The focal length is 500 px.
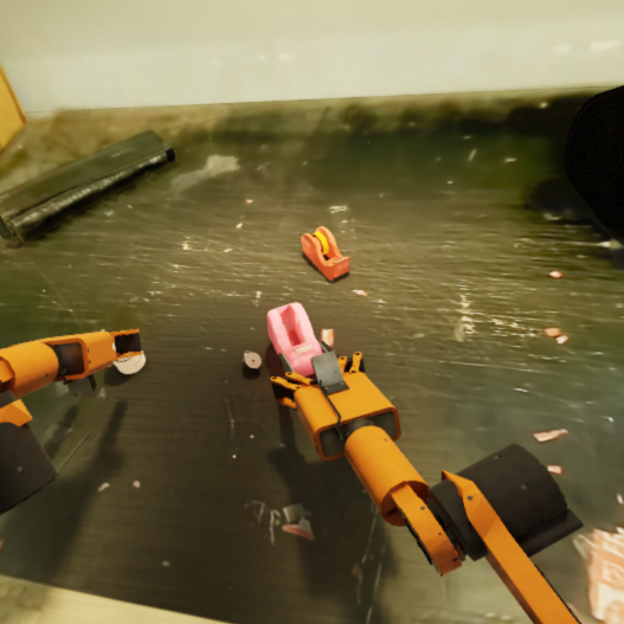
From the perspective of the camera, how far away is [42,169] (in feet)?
3.673

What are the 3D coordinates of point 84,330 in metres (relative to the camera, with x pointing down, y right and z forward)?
(0.030, -0.381, 0.773)

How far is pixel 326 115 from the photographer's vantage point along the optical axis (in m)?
1.220

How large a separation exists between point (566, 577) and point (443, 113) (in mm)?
959

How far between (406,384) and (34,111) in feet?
4.324

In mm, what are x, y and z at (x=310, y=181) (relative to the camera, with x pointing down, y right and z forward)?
(-267, -16, 1036)

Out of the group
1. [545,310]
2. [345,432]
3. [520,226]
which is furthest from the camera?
[520,226]

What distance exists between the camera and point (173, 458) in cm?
62.6

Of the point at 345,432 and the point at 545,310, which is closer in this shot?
the point at 345,432

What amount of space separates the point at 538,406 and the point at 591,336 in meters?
0.147

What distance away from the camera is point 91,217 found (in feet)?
3.224

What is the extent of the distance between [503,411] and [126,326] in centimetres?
55.6

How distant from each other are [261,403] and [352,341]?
16.6 centimetres

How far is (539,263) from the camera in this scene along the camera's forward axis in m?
0.859

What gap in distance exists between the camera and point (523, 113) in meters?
1.176

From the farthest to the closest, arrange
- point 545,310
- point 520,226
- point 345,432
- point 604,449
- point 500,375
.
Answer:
point 520,226
point 545,310
point 500,375
point 604,449
point 345,432

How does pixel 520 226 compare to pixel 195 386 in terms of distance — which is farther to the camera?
pixel 520 226

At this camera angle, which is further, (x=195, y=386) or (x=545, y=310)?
(x=545, y=310)

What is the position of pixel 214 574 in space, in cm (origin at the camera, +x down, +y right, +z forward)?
(28.6, -11.2, 53.8)

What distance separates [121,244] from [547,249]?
29.05 inches

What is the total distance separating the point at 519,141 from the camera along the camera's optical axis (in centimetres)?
110.0

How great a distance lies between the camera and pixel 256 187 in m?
1.030

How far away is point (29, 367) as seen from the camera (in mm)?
376
